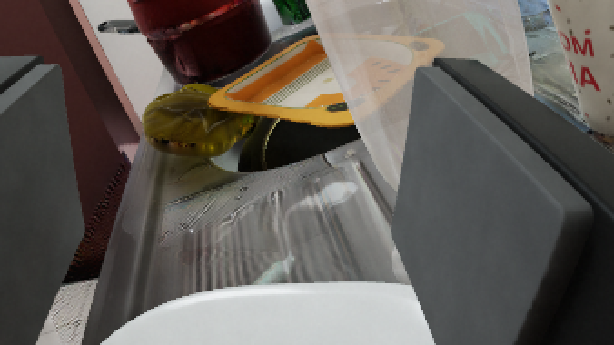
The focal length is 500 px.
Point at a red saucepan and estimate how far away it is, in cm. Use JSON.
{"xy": [240, 24], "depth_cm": 67.4}
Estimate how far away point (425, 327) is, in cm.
18.8
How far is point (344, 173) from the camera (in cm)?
36.2
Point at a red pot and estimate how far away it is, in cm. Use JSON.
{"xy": [200, 4], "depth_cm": 64.3}
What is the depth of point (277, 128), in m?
0.55
